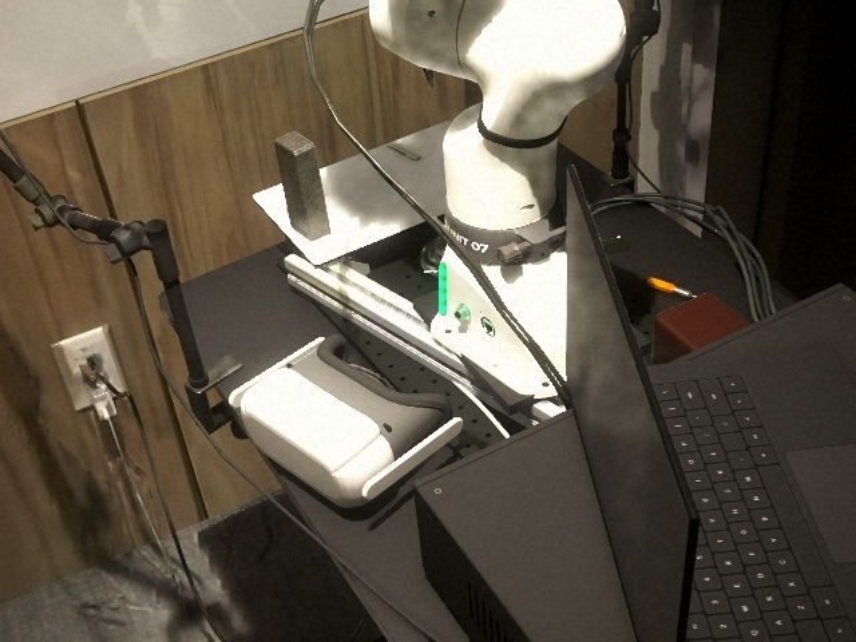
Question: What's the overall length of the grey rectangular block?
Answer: About 0.13 m.

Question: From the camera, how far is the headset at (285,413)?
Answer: About 1.14 m.

